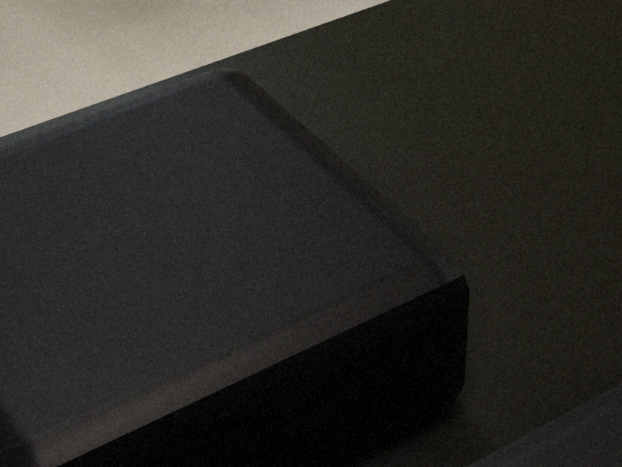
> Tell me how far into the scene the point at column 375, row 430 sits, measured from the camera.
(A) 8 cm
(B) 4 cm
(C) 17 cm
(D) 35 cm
(D)
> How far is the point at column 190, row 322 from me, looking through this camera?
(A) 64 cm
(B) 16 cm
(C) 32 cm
(C)
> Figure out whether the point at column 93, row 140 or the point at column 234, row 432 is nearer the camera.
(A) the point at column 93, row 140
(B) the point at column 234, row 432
(B)
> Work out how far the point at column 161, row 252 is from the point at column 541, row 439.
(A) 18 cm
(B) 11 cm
(B)
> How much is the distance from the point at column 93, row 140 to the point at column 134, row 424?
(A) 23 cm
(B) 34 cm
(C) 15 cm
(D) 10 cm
(D)
